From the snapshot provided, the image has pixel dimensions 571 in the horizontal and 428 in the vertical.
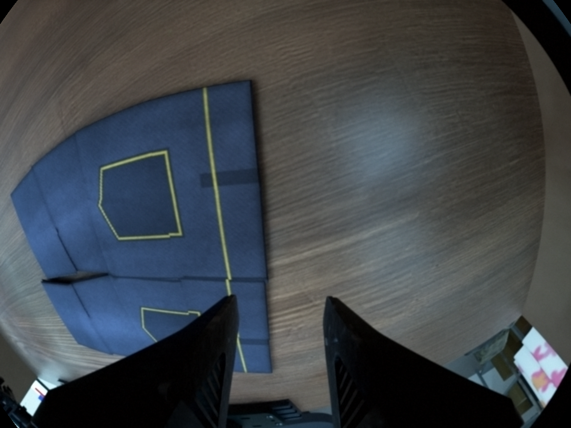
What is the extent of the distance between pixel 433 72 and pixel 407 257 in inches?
5.79

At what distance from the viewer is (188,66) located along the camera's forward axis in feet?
0.417

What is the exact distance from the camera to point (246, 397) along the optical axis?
258 millimetres

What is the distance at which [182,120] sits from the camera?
0.135 meters

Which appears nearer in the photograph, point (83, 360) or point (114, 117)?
point (114, 117)

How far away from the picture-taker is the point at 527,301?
0.209 meters

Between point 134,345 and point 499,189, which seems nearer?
point 499,189

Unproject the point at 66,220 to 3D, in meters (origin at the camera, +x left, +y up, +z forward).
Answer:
(0.209, -0.007, 0.157)

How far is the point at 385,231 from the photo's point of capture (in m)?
0.168

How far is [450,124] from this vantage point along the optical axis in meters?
0.139

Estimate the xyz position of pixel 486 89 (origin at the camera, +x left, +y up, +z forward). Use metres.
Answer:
(-0.166, 0.103, 0.125)

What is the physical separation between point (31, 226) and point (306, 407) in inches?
17.21

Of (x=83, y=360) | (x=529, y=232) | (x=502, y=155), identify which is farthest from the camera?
(x=83, y=360)

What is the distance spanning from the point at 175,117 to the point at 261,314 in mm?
168

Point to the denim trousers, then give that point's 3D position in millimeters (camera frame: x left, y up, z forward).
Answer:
(157, 202), at (93, 8, 155)

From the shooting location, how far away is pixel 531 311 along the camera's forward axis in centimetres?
19.8

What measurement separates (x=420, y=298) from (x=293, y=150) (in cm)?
18.3

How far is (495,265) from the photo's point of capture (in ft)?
0.605
